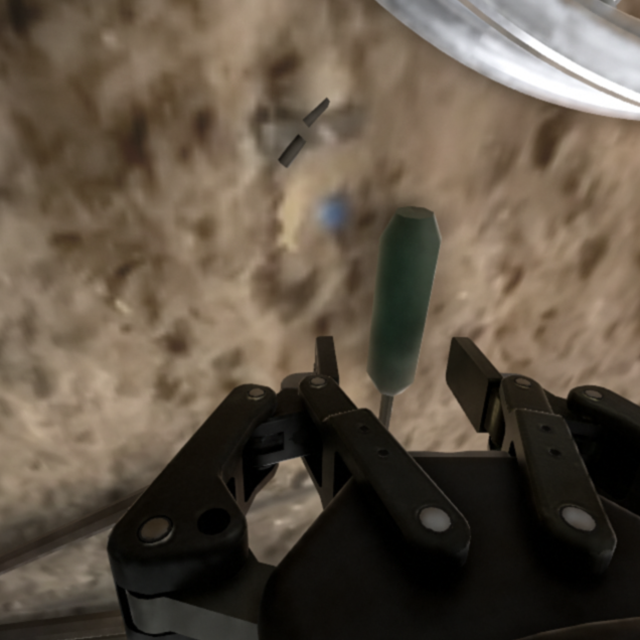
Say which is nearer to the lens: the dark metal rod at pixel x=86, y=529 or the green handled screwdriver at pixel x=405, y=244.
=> the green handled screwdriver
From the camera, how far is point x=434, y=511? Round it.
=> 3 inches
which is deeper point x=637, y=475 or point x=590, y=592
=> point x=637, y=475
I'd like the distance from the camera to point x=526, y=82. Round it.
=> 5 inches
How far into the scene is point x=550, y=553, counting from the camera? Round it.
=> 3 inches
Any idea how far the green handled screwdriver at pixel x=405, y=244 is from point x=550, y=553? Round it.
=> 4 inches
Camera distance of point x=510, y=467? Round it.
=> 4 inches
